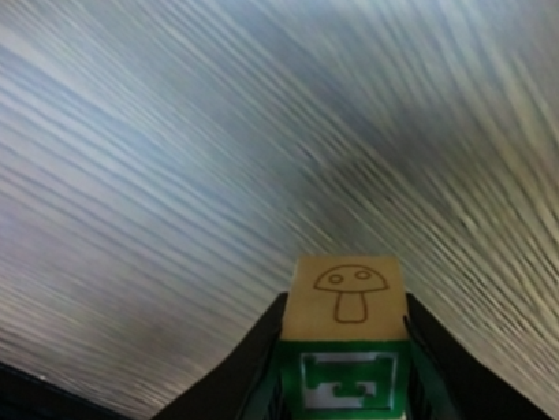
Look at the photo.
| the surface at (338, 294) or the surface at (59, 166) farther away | the surface at (59, 166) |
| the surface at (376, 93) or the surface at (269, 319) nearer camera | the surface at (269, 319) |
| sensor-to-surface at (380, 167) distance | 178mm |
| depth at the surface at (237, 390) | 56mm |
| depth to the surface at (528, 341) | 216mm |
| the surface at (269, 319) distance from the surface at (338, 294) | 17mm |
